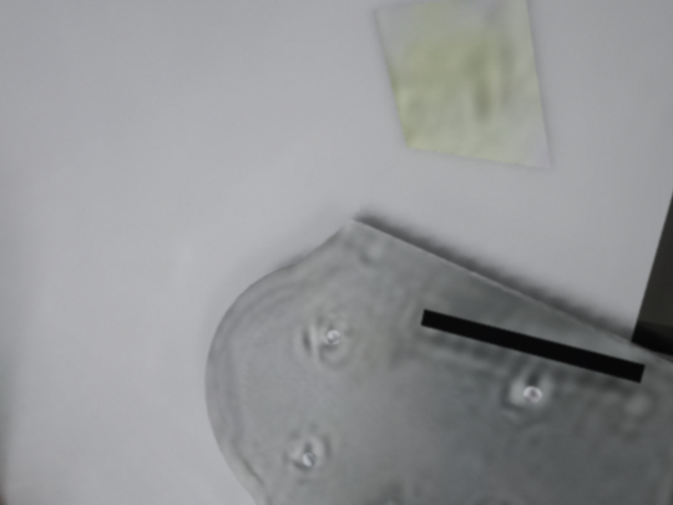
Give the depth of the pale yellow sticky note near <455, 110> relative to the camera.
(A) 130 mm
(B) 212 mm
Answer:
B
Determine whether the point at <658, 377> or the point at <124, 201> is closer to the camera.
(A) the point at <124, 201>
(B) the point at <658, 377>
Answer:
B
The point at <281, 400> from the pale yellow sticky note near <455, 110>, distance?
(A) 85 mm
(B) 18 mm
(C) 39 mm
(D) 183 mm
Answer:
D
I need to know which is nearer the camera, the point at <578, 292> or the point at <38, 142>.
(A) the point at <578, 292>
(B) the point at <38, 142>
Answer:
A
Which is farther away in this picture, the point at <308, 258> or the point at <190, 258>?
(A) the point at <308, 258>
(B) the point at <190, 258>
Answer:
B
